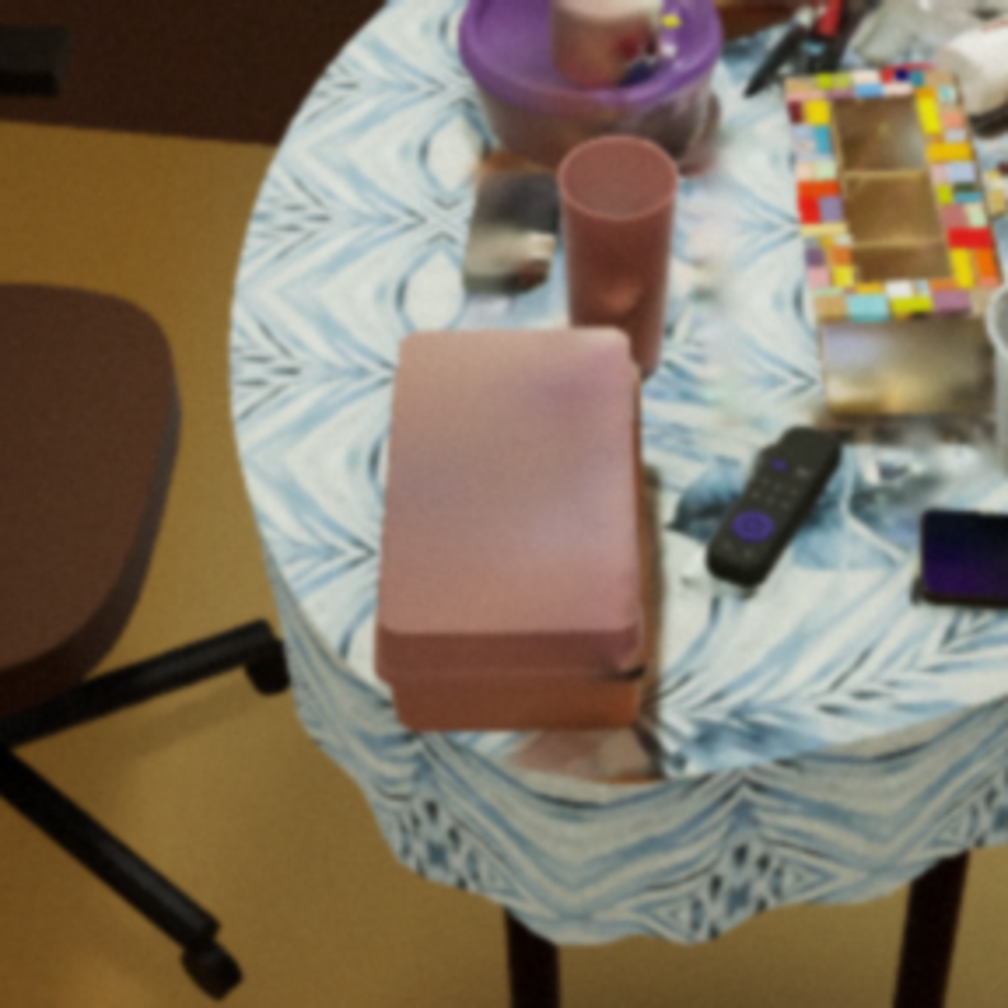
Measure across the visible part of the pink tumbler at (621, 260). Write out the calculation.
Actual size: about 6.9 cm
Edges: (564, 260), (671, 260)
Size in the image = 671 - 564 = 107 px
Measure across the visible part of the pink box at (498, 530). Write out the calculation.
Actual size: about 15.1 cm
Edges: (382, 530), (643, 530)
Size in the image = 643 - 382 = 261 px
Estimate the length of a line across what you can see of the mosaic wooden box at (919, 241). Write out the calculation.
Actual size: about 12.6 cm
Edges: (805, 255), (993, 232)
Size in the image = sqrt((993 - 805)^2 + (255 - 232)^2) = 189 px
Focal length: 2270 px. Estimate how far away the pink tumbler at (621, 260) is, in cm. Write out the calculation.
Depth = focal length * actual size / size in the image = 2270 * 6.9 / 107 = 146.4 cm
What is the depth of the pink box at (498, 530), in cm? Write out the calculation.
Depth = focal length * actual size / size in the image = 2270 * 15.1 / 261 = 131.3 cm
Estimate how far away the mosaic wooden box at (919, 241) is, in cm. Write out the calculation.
Depth = focal length * actual size / size in the image = 2270 * 12.6 / 189 = 151.3 cm
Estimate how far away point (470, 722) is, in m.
1.309
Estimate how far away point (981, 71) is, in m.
1.704
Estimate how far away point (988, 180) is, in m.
1.696
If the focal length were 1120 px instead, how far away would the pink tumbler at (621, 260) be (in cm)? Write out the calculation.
Depth = focal length * actual size / size in the image = 1120 * 6.9 / 107 = 72.2 cm
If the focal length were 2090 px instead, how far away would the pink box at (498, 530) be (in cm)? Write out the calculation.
Depth = focal length * actual size / size in the image = 2090 * 15.1 / 261 = 120.9 cm
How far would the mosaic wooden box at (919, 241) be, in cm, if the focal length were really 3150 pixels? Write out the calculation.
Depth = focal length * actual size / size in the image = 3150 * 12.6 / 189 = 210.0 cm
